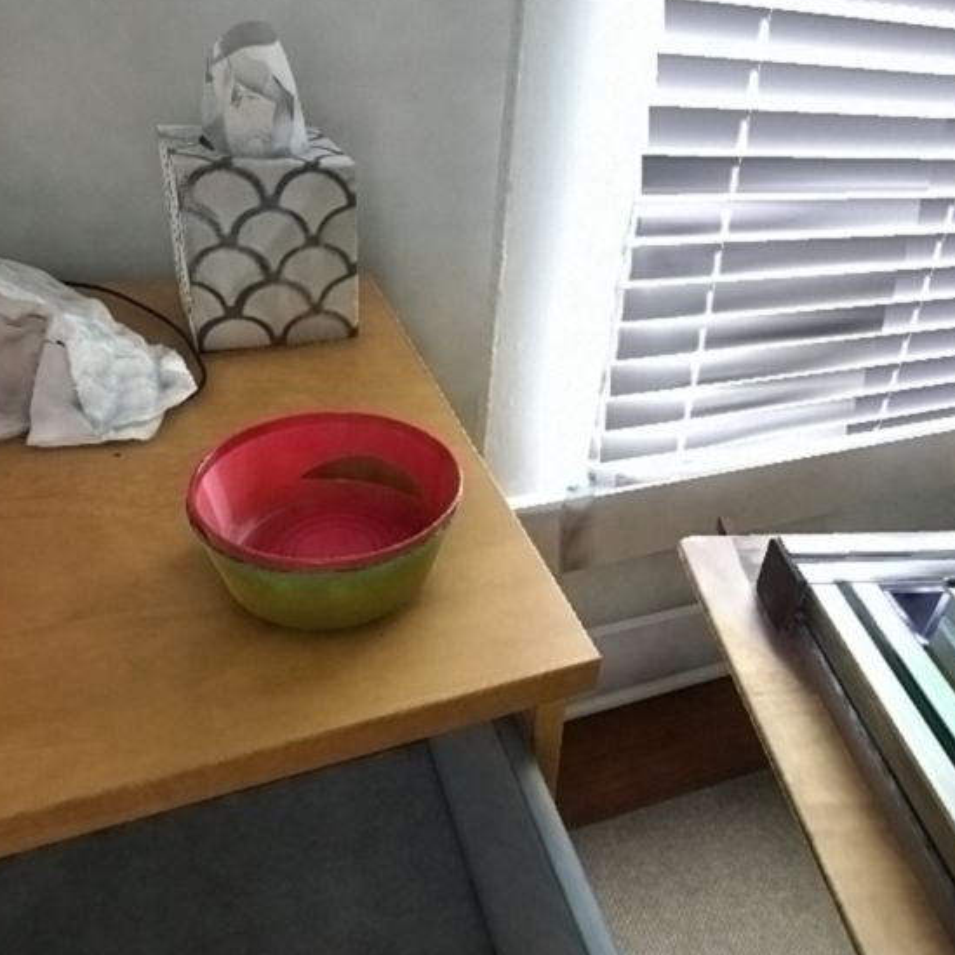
The real width of the patterned tissue box near <232, 230> is roughly 13.1cm.
Based on the photo, the length of the patterned tissue box near <232, 230> is estimated at 20.8cm.
By my estimate, the red bowl near <261, 503> is 40.4cm from the camera.
Seen from the camera, the white crumpled tissues near <60, 404> lie at a depth of 45.4cm.
The patterned tissue box near <232, 230> sits 52.2cm from the camera.
